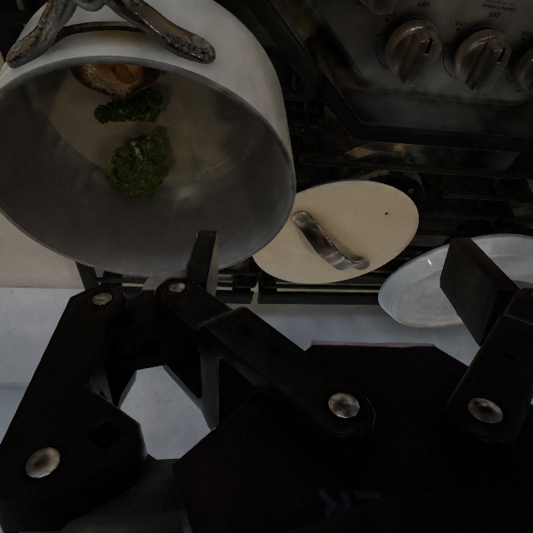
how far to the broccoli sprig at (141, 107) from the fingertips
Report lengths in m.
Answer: 0.203 m
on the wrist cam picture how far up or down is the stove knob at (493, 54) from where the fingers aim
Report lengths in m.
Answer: 0.053 m up
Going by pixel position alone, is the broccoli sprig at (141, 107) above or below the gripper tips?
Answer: above
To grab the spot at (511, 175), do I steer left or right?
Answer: right
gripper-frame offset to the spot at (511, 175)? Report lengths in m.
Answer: 0.236 m right; 0.067 m down; 0.290 m forward
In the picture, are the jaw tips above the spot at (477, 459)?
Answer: yes
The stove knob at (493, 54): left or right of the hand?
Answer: right
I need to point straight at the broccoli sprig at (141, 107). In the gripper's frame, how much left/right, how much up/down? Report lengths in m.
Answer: 0.113 m left; 0.023 m up
